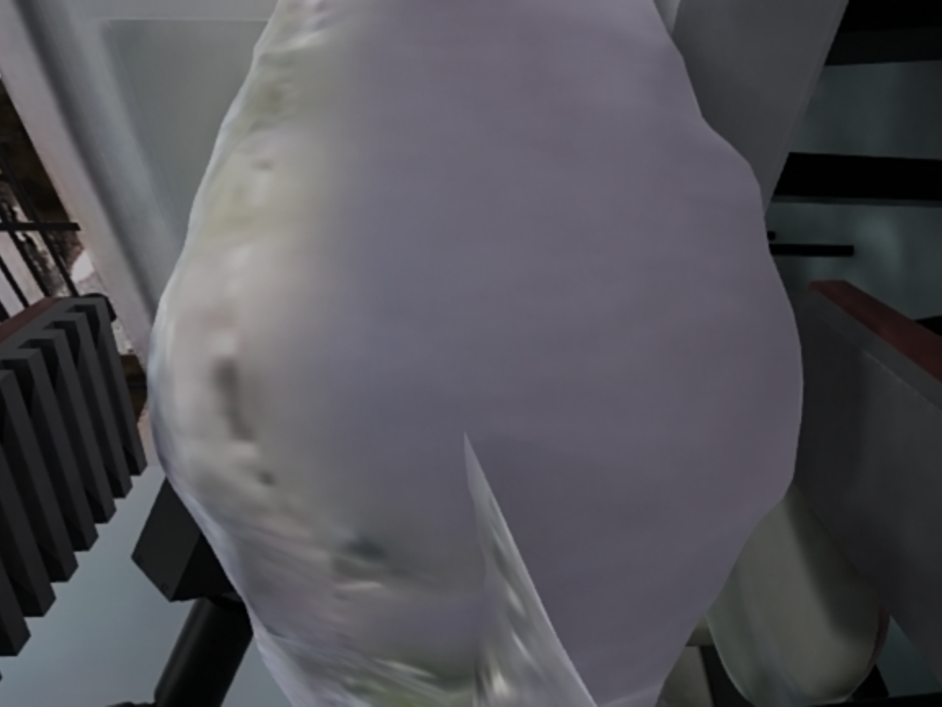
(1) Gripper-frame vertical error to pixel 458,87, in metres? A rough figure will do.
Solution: Up by 0.03 metres.
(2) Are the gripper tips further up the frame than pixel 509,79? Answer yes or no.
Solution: No.
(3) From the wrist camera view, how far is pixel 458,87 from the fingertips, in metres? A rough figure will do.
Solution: 0.03 metres.
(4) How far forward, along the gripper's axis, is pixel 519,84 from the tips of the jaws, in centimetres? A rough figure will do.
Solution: 1 centimetre.
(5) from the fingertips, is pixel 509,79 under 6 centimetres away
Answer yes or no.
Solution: Yes.
